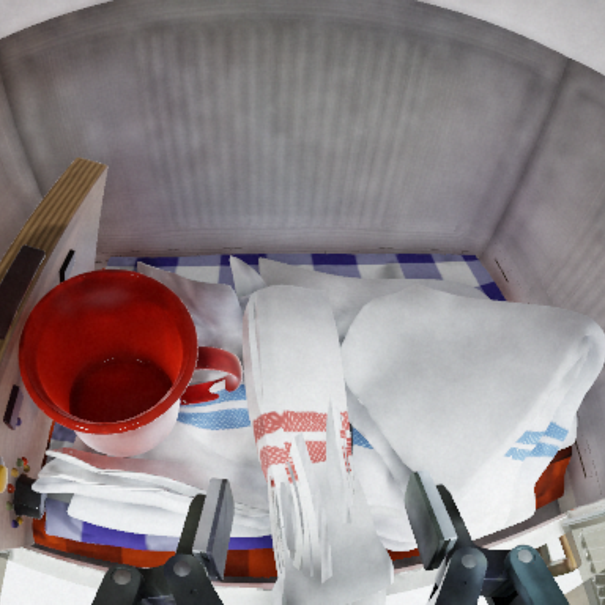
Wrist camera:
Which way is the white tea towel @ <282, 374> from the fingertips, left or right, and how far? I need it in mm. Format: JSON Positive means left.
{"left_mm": 17}
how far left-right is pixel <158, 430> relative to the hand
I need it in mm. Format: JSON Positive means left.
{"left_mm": 87}
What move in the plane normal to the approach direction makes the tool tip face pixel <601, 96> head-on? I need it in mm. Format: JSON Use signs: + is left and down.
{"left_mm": -211, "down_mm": -203}
